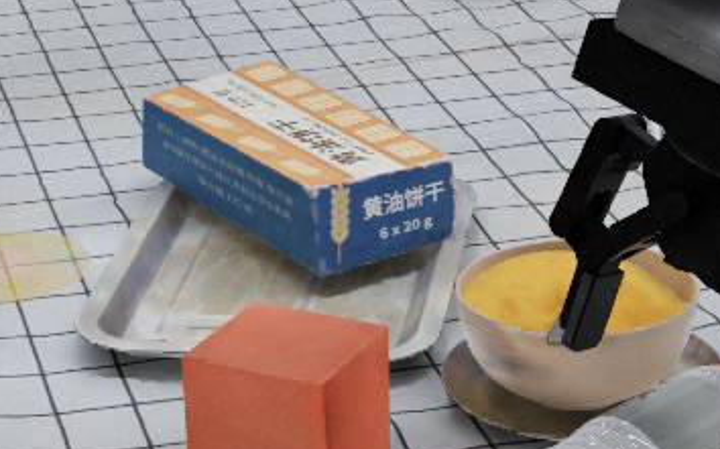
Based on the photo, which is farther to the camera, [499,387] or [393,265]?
[393,265]

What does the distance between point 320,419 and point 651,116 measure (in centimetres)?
20.9

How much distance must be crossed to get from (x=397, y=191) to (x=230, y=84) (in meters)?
0.174

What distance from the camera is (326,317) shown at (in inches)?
45.08

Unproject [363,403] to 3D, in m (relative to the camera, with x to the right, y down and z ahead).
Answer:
(0.001, 0.079, 1.122)

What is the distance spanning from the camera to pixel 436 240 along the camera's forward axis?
1.359 meters

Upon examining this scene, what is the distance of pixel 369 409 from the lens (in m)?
1.129

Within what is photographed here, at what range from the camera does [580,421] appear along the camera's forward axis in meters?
1.192

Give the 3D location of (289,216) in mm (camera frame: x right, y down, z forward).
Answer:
(-37, -4, 1334)

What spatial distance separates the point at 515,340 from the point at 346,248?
185 mm

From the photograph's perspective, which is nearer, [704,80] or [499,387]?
[704,80]

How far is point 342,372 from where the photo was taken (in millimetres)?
1098

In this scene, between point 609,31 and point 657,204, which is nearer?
point 609,31

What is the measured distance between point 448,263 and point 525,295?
0.130 meters

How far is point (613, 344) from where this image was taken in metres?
1.154

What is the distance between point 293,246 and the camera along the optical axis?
4.392 feet

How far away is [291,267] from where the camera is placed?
53.87 inches

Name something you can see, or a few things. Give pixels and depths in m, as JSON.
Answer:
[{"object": "clear water bottle", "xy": [653, 437], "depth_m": 1.066}, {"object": "orange red cube", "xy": [271, 441], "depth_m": 1.106}]
